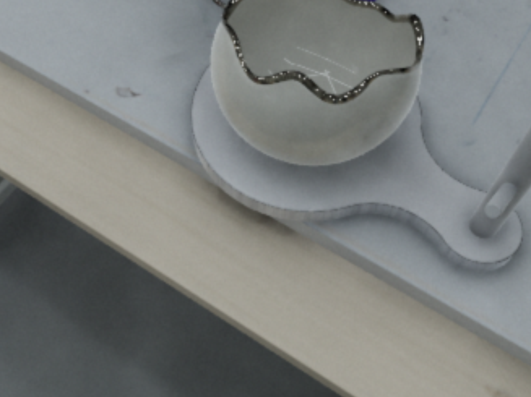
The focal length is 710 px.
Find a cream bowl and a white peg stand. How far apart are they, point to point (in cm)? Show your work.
Cream bowl: at (284, 73), depth ≈ 40.5 cm
White peg stand: at (397, 187), depth ≈ 48.1 cm
Difference across the image ≈ 10.8 cm
Depth difference = 48.1 − 40.5 = 7.6 cm
Distance = √(difference across the image² + depth difference²) = √(10.8² + 7.6²) = 13.2 cm
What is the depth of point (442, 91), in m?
0.53
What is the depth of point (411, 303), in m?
0.48
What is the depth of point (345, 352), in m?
0.47
